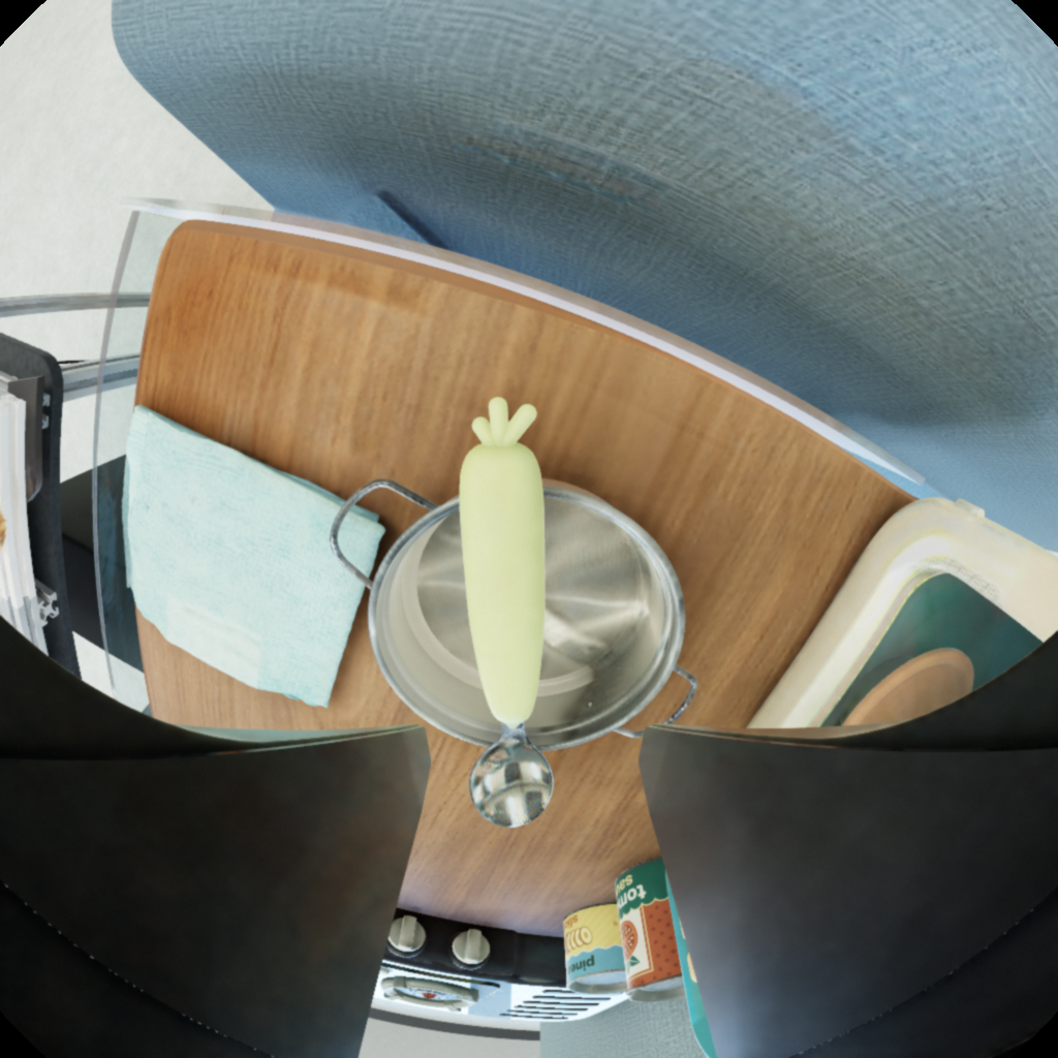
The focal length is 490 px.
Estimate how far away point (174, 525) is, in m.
0.160
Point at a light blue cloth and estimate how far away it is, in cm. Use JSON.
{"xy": [275, 576], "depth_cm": 16.8}
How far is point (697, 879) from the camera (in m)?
0.058
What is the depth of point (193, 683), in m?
0.201
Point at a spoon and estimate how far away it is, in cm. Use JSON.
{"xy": [505, 568], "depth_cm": 12.2}
